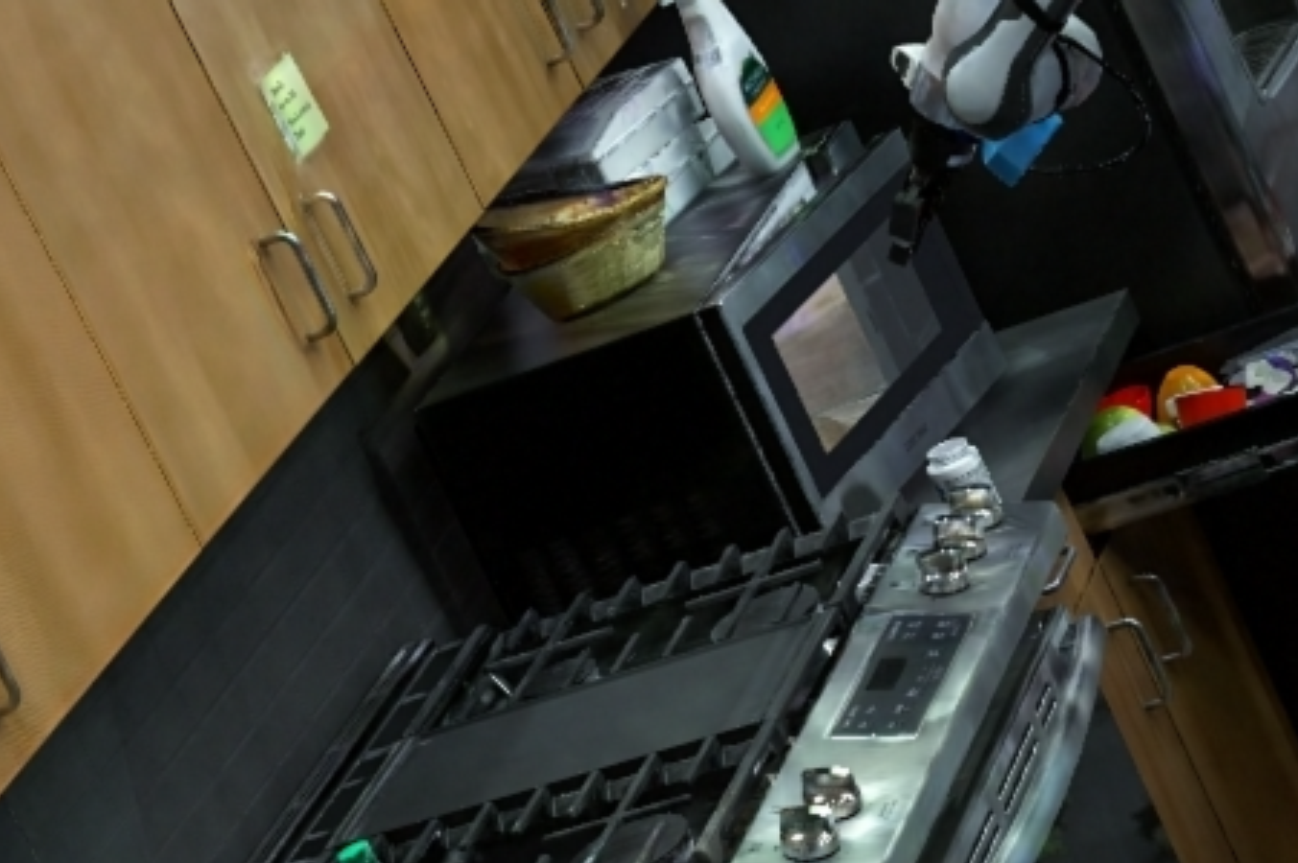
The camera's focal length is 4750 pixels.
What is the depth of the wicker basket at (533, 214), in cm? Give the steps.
Real size ≈ 19.5 cm
Opposite edges: (475, 237), (664, 208)
Apparent size = √((664 − 475)² + (237 − 208)²) = 191 px
Distance = focal length × real size / apparent size = 4750 × 19.5 / 191 = 484.9 cm
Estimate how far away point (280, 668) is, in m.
4.626
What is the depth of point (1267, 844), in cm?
514.3
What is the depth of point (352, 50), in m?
4.469
